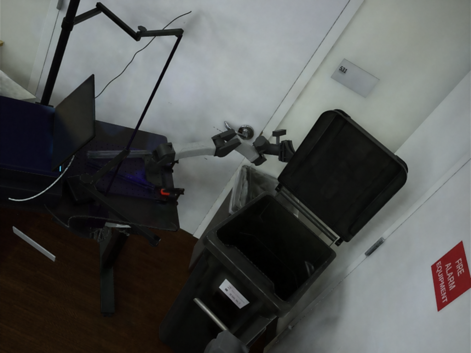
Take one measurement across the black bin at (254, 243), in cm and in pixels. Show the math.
Physical size ≈ 46.6 cm
Edge pixels: (237, 210), (315, 280)
Apparent size = √((315 - 237)² + (280 - 210)²) = 105 px
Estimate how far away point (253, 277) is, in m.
2.068
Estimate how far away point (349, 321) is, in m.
2.148
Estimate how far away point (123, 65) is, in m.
2.664
